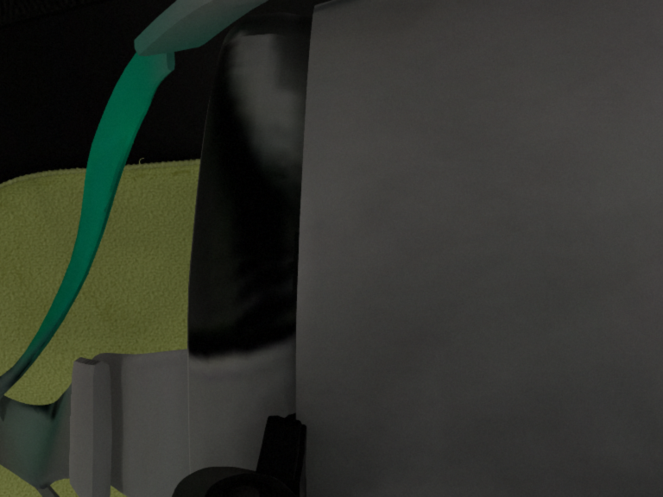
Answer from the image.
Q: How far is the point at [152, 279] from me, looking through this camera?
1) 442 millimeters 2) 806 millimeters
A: 1
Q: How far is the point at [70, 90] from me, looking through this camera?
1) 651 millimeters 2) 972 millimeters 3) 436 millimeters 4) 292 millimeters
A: 3
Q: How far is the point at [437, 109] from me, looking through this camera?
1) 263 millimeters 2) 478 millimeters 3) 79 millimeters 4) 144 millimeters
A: 4
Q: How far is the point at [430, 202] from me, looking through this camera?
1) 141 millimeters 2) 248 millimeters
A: 1
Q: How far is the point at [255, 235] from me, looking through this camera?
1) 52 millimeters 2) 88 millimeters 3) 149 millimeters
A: 3
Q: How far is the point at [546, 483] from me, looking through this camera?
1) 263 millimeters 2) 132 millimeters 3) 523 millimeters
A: 2
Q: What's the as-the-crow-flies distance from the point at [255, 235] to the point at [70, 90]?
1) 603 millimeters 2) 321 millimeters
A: 2
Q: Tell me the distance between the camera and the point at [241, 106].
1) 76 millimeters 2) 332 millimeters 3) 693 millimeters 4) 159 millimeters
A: 4
